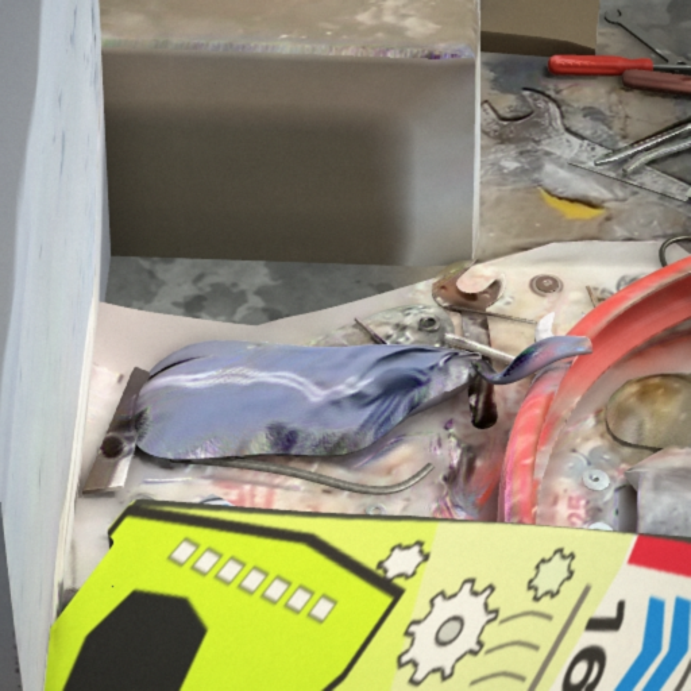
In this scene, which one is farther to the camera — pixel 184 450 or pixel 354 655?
pixel 184 450

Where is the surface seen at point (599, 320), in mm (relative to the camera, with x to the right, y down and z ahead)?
(187, -18, 1857)

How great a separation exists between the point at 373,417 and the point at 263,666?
10.26 inches

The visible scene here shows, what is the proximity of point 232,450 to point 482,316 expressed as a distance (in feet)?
0.788

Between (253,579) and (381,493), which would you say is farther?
(381,493)

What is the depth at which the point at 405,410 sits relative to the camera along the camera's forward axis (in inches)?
73.29

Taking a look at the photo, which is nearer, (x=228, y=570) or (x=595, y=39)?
(x=228, y=570)

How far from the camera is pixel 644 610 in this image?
1.667 m

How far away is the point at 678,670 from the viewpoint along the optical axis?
64.81 inches

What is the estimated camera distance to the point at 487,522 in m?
1.701

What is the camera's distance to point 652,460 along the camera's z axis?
184.1 centimetres

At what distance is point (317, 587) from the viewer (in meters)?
1.683

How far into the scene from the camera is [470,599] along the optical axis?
1.675 meters

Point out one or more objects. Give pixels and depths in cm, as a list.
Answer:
- silver pliers (629, 151): 208.4 cm
- brown curved hardware (441, 286): 197.5 cm
- blue bag (319, 397): 185.7 cm
- steel strip (111, 459): 182.9 cm
- red screwdriver (603, 65): 215.1 cm

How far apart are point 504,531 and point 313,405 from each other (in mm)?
218

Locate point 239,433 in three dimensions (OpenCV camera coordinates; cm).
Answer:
(-7.7, 6.4, 184.1)

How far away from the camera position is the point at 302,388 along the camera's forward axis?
1862mm

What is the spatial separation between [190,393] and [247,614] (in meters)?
0.238
